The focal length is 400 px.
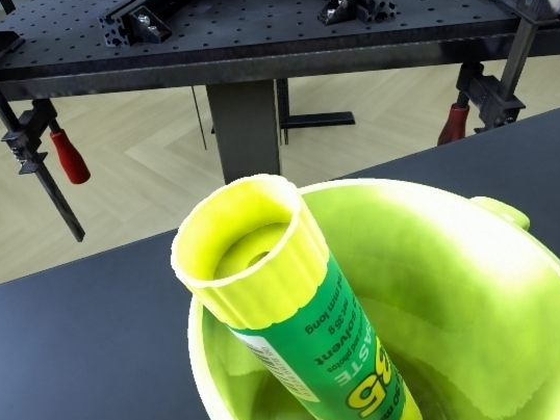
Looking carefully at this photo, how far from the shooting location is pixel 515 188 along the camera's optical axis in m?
0.253

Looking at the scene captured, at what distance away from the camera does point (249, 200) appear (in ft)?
0.311

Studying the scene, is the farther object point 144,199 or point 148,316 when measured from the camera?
point 144,199

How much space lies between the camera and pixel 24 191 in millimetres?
1463

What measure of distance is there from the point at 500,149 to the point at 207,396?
0.269 meters

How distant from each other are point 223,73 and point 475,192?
24.8 centimetres

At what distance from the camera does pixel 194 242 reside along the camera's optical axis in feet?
0.298

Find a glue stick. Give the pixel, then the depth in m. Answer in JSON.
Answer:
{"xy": [231, 248], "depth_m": 0.099}

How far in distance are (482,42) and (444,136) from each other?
146 millimetres

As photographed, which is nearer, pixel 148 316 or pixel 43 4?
pixel 148 316

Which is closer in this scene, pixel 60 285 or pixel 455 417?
pixel 455 417

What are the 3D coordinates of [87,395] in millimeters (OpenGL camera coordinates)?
(-87, -85, -173)

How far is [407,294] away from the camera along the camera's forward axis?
0.146 meters

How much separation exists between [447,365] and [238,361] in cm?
7.6

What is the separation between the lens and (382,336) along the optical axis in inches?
6.72

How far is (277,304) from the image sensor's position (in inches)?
2.99

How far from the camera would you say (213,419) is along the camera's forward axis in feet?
0.244

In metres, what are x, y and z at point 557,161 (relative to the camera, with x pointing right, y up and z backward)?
(0.171, 0.030, -0.268)
